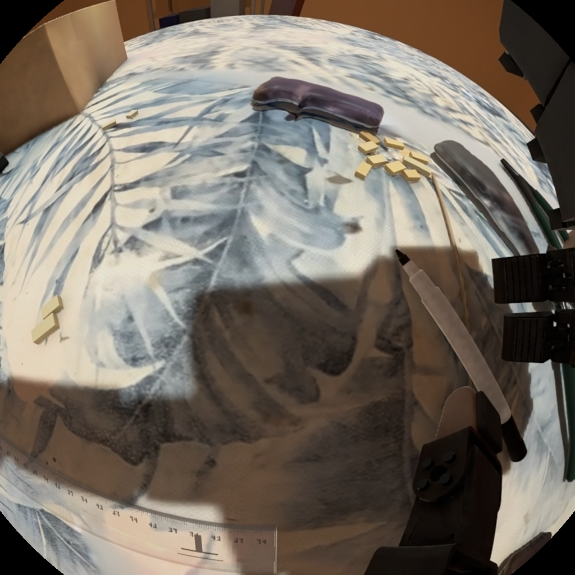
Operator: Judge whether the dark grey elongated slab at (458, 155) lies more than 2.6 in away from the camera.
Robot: Yep
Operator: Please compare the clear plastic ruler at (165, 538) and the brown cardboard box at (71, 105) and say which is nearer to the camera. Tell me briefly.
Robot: It looks like the clear plastic ruler is nearer.
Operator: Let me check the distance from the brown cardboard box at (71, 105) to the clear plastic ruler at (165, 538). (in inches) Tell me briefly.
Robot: It's about 14.3 in.
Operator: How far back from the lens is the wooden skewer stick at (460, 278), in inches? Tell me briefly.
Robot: Somewhere near 4.6 in.
